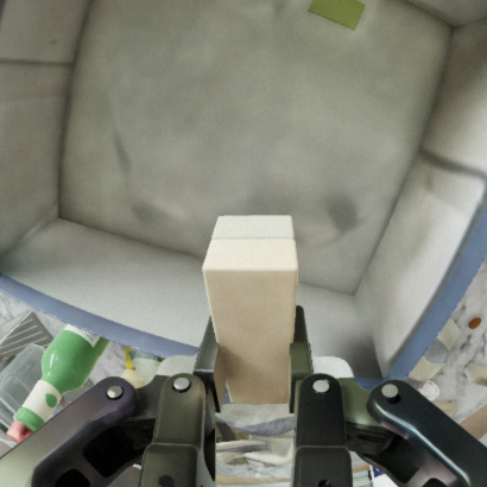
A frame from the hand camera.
What forward advance puts the fingertips level with the green note at (324, 1)?
Answer: 0.125 metres or so.
How much do I need to move up or down, in my own frame, to center the gripper on the green note at (324, 1)?
Answer: Just 0.176 metres up.
Looking at the image, does the green note at (324, 1) sit to the right of the end effector? (yes/no)
Answer: yes
